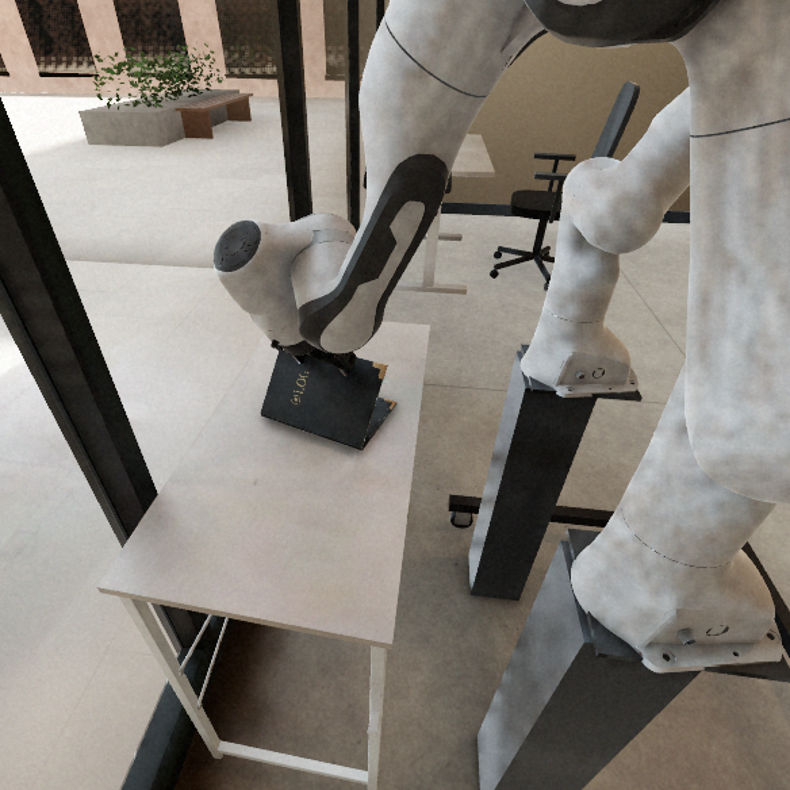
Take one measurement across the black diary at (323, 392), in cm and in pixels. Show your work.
True span ≈ 23.9 cm
Edge pixels: (270, 376), (390, 412)
Apparent span = sqrt((390 - 270)^2 + (412 - 376)^2) = 125 px
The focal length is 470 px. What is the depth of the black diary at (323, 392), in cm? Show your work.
Depth = focal length * true span / apparent span = 470 * 23.9 / 125 = 89.9 cm
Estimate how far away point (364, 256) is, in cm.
46.8
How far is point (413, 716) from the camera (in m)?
1.158
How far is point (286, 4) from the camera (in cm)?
143.7
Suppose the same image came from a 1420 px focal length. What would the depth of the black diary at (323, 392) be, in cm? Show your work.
Depth = focal length * true span / apparent span = 1420 * 23.9 / 125 = 271.5 cm
